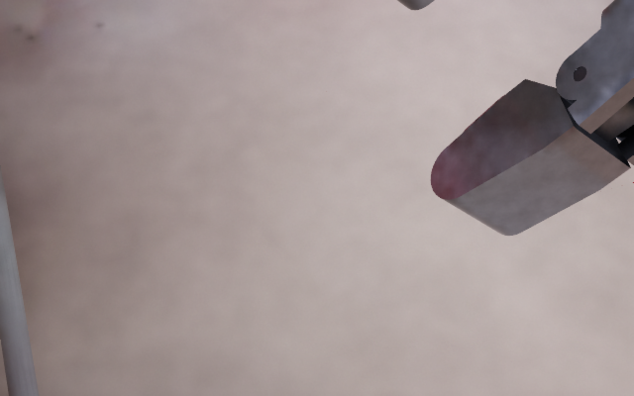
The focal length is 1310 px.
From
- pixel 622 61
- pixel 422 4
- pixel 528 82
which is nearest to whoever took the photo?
pixel 622 61

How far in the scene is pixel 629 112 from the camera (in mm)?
403

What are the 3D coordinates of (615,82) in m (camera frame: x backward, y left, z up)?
(-0.387, -0.088, 0.034)

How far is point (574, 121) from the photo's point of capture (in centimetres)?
39.7

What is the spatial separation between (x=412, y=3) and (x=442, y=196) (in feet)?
0.387

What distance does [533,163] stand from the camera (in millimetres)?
404

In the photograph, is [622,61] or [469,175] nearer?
[622,61]

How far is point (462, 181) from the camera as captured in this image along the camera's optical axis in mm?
417

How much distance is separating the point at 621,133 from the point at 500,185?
0.042 metres

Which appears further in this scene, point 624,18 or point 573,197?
point 573,197

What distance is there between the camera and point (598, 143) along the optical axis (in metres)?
0.403

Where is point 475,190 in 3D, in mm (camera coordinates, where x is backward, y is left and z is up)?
(-413, -50, 2)

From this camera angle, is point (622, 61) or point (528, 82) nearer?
point (622, 61)

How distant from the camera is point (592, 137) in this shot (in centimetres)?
40.2

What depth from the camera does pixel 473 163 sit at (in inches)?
16.40

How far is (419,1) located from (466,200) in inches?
4.76

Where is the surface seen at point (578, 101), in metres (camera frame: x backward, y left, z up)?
(-0.394, -0.078, 0.029)

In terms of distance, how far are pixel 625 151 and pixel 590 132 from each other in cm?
2.1

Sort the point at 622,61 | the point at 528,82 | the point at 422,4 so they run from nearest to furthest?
1. the point at 622,61
2. the point at 528,82
3. the point at 422,4

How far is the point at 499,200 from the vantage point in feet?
1.375

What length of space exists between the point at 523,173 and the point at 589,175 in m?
0.022

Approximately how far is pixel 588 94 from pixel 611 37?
1.9 cm

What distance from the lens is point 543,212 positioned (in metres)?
0.427
